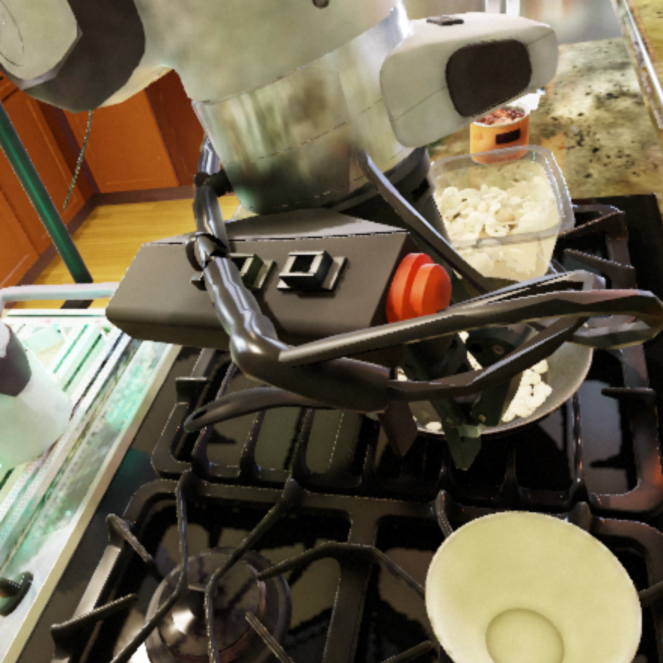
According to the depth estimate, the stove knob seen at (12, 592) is 55.8cm from the camera.
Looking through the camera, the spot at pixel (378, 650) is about 46.8cm away.
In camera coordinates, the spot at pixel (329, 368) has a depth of 14.1cm.
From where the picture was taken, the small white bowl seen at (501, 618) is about 41.7cm away.
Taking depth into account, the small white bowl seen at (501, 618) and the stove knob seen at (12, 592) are 44.0cm apart.
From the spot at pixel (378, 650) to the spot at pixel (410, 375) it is 26.9cm.
